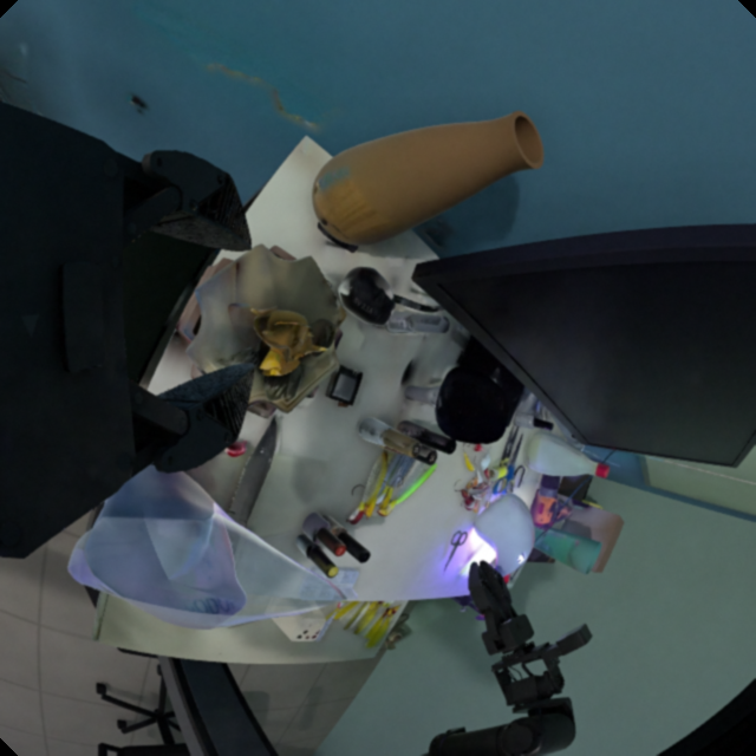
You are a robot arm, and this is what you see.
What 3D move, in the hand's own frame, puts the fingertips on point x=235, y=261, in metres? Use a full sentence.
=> It's 0.042 meters to the left, 0.036 meters up and 0.063 meters forward.
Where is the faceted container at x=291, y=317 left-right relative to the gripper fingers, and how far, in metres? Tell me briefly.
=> It's 0.007 meters to the right.
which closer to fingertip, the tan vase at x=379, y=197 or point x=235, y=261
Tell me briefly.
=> Point x=235, y=261.
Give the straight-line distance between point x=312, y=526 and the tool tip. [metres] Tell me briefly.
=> I'd put it at 0.289 meters.
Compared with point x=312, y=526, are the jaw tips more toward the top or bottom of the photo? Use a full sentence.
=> The jaw tips are nearer the top of the photo than point x=312, y=526.
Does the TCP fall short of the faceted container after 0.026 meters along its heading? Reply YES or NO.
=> YES
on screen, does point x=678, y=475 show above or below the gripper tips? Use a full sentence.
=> Point x=678, y=475 appears below the gripper tips in the camera image.
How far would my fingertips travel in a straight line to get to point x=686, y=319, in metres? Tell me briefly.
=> I estimate 0.318 meters.
